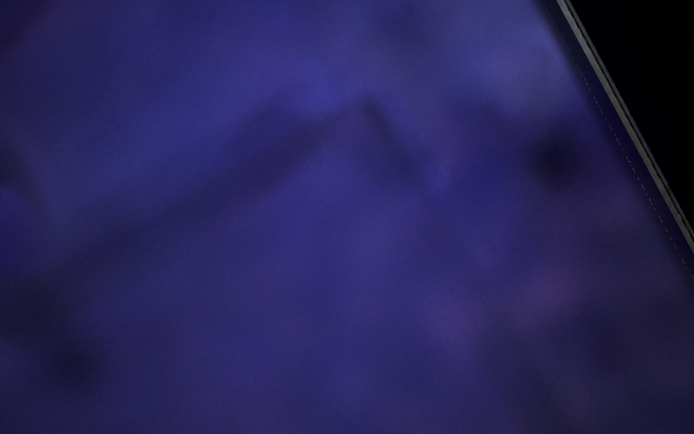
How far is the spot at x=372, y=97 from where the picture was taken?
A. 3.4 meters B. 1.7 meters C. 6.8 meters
A.
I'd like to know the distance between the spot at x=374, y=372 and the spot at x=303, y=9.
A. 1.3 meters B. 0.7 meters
B.
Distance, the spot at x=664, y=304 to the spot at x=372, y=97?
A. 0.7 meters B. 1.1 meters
A.
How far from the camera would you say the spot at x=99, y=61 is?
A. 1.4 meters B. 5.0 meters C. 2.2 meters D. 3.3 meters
D.
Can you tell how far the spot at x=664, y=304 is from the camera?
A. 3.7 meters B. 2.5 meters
A.
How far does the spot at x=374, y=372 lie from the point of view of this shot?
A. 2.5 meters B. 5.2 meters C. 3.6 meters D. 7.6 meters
C.
